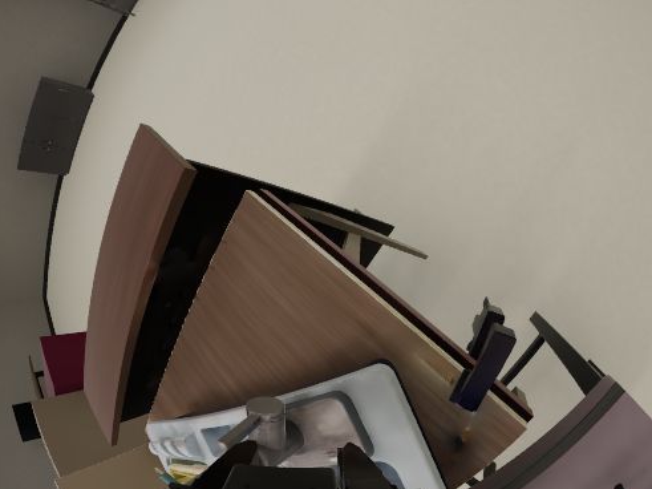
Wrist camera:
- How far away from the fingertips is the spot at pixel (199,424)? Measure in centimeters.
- Looks like 19.9 centimeters.
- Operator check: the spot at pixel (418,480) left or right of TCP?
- Right.
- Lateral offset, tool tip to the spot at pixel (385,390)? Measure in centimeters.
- 5.3 centimeters right.
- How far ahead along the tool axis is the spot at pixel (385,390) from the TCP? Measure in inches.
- Looks like 1.7 inches.
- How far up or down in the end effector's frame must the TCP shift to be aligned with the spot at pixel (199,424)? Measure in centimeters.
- It's 5.5 centimeters down in the gripper's frame.
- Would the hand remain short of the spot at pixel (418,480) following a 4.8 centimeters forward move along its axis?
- no
